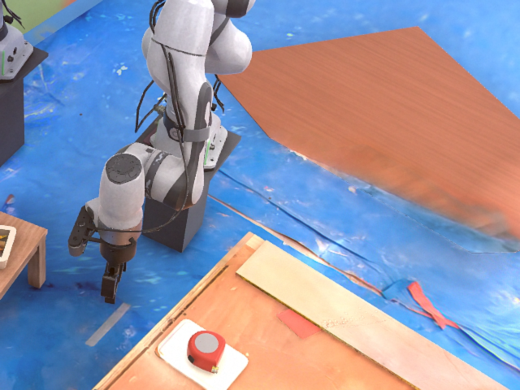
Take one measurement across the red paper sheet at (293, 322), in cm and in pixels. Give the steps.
Real size: about 9.1 cm
Opposite edges: (278, 313), (312, 334)
Size in the image = sqrt((312 - 278)^2 + (334 - 313)^2) = 40 px
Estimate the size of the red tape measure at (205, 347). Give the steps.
Real size: about 8.1 cm
Opposite edges: (199, 367), (211, 330)
Size in the image = sqrt((211 - 199)^2 + (367 - 330)^2) = 39 px
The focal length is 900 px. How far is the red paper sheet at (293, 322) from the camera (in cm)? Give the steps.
Depth = focal length * real size / size in the image = 900 * 9.1 / 40 = 204.8 cm
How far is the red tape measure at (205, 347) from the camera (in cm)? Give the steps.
Depth = focal length * real size / size in the image = 900 * 8.1 / 39 = 186.9 cm
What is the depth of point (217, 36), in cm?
197.8
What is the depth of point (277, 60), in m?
3.27
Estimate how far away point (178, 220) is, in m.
2.47
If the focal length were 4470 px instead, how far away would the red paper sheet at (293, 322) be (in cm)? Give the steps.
Depth = focal length * real size / size in the image = 4470 * 9.1 / 40 = 1016.9 cm
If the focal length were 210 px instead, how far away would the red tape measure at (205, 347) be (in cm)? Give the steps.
Depth = focal length * real size / size in the image = 210 * 8.1 / 39 = 43.6 cm
